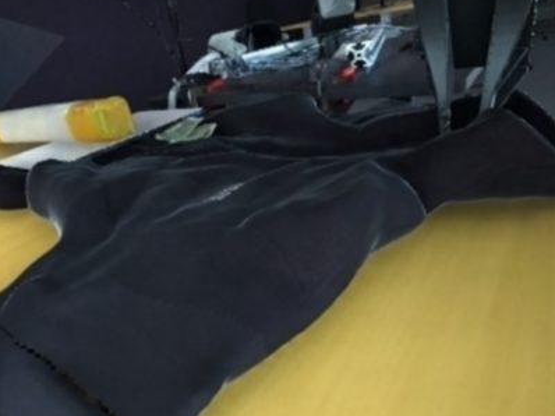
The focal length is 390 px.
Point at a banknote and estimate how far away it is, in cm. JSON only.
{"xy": [183, 129], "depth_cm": 58.4}
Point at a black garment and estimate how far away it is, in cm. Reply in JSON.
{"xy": [163, 291], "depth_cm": 22.0}
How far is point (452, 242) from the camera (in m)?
0.242
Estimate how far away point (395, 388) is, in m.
0.160
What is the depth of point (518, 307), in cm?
18.6
